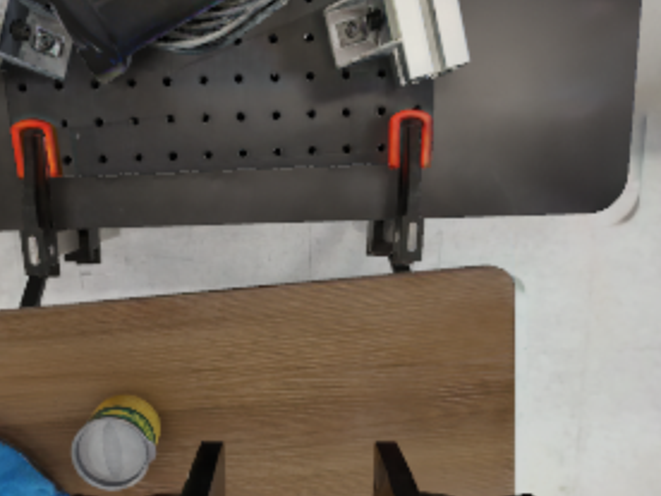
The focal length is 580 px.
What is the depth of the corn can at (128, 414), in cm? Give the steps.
Real size ≈ 5.7 cm
Edge pixels: (98, 405), (160, 425)
Size in pixels = √((160 - 98)² + (425 - 405)²) = 65 px
Distance from the camera = focal length × real size / size in pixels = 580 × 5.7 / 65 = 50.9 cm
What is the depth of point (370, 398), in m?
0.54
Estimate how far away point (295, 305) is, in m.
0.52
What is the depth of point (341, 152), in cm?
41.6
